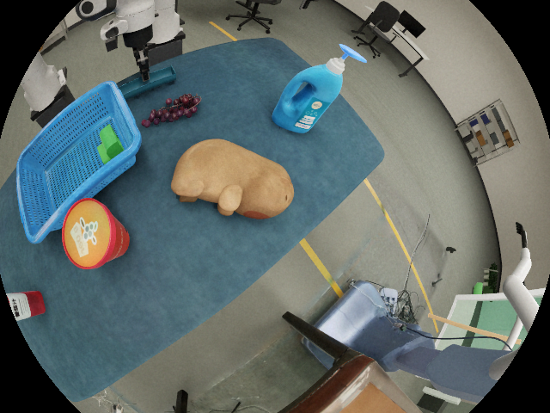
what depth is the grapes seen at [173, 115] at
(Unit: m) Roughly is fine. ~0.39 metres.
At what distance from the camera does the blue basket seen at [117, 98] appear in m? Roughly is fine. ~0.28 metres.
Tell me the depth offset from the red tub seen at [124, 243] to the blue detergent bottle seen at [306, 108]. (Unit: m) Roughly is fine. ~0.13 metres.
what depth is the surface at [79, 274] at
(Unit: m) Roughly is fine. ~0.26 metres.
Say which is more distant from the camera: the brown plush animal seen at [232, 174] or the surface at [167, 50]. The surface at [167, 50].
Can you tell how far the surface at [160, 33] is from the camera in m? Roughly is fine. ~0.41 metres.
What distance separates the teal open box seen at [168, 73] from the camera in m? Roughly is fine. ~0.43 metres.
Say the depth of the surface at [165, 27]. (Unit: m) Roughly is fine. ~0.40 metres.
